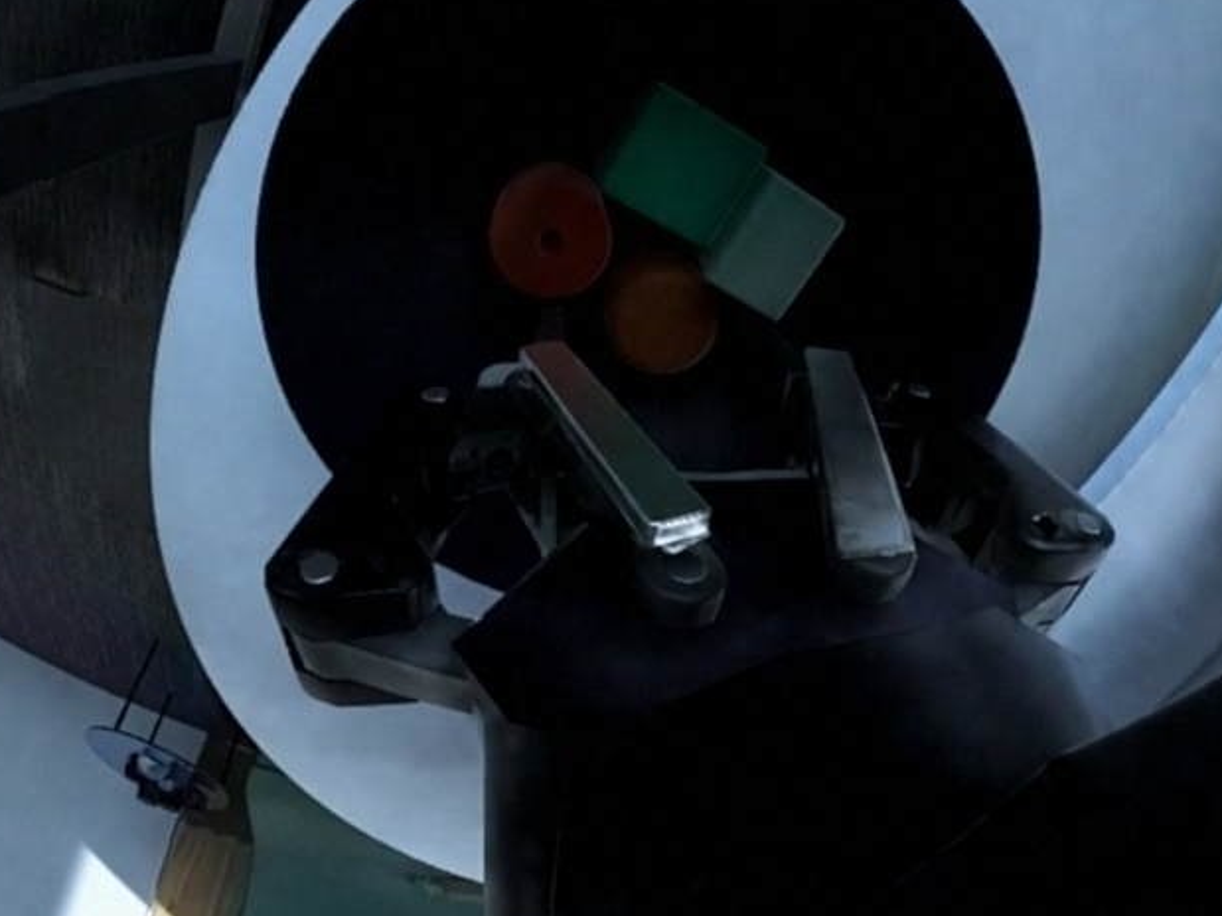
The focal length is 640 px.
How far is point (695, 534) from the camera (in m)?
0.07
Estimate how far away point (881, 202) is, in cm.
15.9
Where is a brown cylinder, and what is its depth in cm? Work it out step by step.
Pixel: (656, 326)
Opposite edges: (660, 248), (660, 373)
Span in pixels = 373 - 248 = 125 px
True span: about 3.4 cm
Distance = focal length * true span / span in pixels = 640 * 3.4 / 125 = 17.4 cm
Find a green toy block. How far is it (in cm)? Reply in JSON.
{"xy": [658, 160], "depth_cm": 14.6}
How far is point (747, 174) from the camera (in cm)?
14.8
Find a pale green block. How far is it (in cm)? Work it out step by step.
Pixel: (770, 267)
Opposite edges: (728, 217), (810, 274)
Span in pixels = sqrt((810 - 728)^2 + (274 - 217)^2) = 100 px
True span: about 2.4 cm
Distance = focal length * true span / span in pixels = 640 * 2.4 / 100 = 15.4 cm
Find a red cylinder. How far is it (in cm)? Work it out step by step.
Pixel: (571, 235)
Opposite edges: (489, 229), (611, 229)
Span in pixels = 611 - 489 = 122 px
True span: about 2.9 cm
Distance = focal length * true span / span in pixels = 640 * 2.9 / 122 = 15.2 cm
